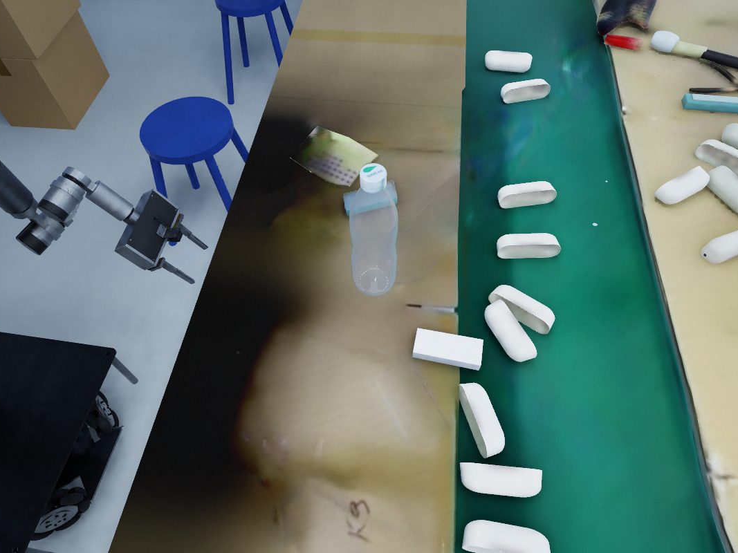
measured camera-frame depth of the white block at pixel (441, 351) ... 31 inches
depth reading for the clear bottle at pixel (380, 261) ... 31 inches
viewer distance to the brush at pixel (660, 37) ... 48 inches
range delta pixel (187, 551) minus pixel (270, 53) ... -77 inches
